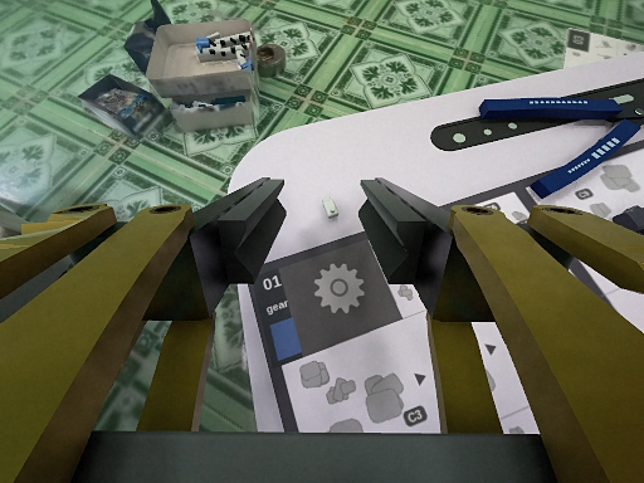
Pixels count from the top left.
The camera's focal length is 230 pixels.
Comparing the blue handled nippers at x=516, y=108 with the grey open box at x=170, y=45, the object at greater depth is the grey open box.
Looking at pixel x=262, y=72 and the small open box at x=149, y=116, the one further back is pixel x=262, y=72.
Seen from the camera, the short metal cylinder at x=267, y=53 lies at a depth of 59.1 cm.
Straight-line distance, the blue handled nippers at x=516, y=108 to the small open box at x=149, y=116: 63.3 cm.
